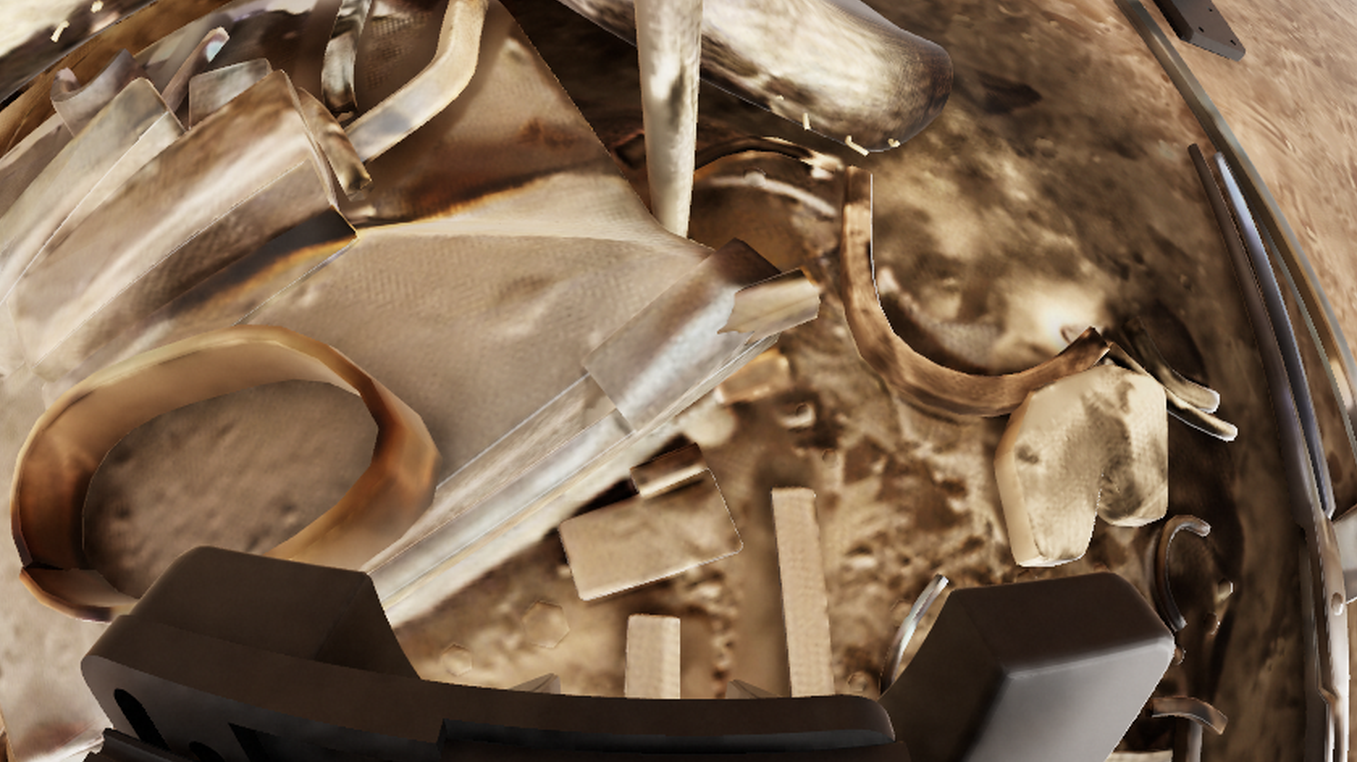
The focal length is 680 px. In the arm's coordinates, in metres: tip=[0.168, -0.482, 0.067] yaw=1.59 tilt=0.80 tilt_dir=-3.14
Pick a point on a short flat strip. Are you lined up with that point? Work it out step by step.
Short flat strip: at (658, 646)
Where the gripper would land if it went straight down: (639, 683)
Offset right in the image ≈ 0.005 m
Offset up in the image ≈ 0.012 m
Image right, in the arm's axes = (cos(yaw), sin(yaw)) = (cos(1.59), sin(1.59)) = (-0.019, 1.000)
Image up, in the arm's axes = (-sin(yaw), cos(yaw)) = (-1.000, -0.019)
Move = offset right × image right + offset up × image up = 0.005 × (-0.019, 1.000) + 0.012 × (-1.000, -0.019) = (-0.012, 0.005) m
New position = tip + move = (0.168, -0.482) + (-0.012, 0.005) = (0.156, -0.477) m
Length of the move = √((-0.012)² + 0.005²) = 0.013 m
Lined up (within 0.02 m)? 0.013 < 0.02, so yes
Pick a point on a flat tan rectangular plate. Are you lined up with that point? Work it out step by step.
Flat tan rectangular plate: at (617, 556)
Where the gripper would land if it went straight down: (639, 683)
Offset right in the image ≈ -0.008 m
Offset up in the image ≈ 0.039 m
Image right, in the arm's axes = (cos(yaw), sin(yaw)) = (cos(1.59), sin(1.59)) = (-0.019, 1.000)
Image up, in the arm's axes = (-sin(yaw), cos(yaw)) = (-1.000, -0.019)
Move = offset right × image right + offset up × image up = -0.008 × (-0.019, 1.000) + 0.039 × (-1.000, -0.019) = (-0.039, -0.009) m
New position = tip + move = (0.168, -0.482) + (-0.039, -0.009) = (0.129, -0.491) m
Length of the move = √((-0.039)² + (-0.009)²) = 0.040 m
Lined up (within 0.02 m)? 0.040 ≥ 0.02, so no
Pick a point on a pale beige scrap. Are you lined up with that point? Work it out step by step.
Pale beige scrap: at (1058, 467)
Where the gripper would land if it went straight down: (639, 683)
Offset right in the image ≈ 0.139 m
Offset up in the image ≈ 0.063 m
Image right, in the arm's axes = (cos(yaw), sin(yaw)) = (cos(1.59), sin(1.59)) = (-0.019, 1.000)
Image up, in the arm's axes = (-sin(yaw), cos(yaw)) = (-1.000, -0.019)
Move = offset right × image right + offset up × image up = 0.139 × (-0.019, 1.000) + 0.063 × (-1.000, -0.019) = (-0.066, 0.138) m
New position = tip + move = (0.168, -0.482) + (-0.066, 0.138) = (0.102, -0.344) m
Length of the move = √((-0.066)² + 0.138²) = 0.153 m
Lined up (within 0.02 m)? 0.153 ≥ 0.02, so no
